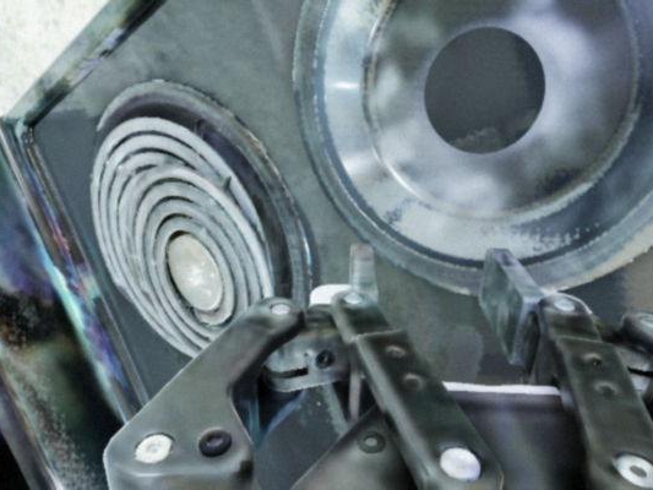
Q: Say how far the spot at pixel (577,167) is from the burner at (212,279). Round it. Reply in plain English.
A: Looks like 9 inches.
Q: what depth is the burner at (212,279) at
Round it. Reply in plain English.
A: Close to 12 inches.
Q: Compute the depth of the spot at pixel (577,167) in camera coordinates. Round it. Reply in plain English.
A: Roughly 8 inches from the viewpoint.
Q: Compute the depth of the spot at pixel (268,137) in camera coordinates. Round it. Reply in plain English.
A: Maybe 11 inches.
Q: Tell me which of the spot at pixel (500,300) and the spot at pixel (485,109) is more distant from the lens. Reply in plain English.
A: The spot at pixel (485,109) sits farther back.
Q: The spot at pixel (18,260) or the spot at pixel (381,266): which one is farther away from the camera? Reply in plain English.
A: The spot at pixel (18,260) is further.
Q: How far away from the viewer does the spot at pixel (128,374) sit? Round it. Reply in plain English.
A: 18 inches from the camera.
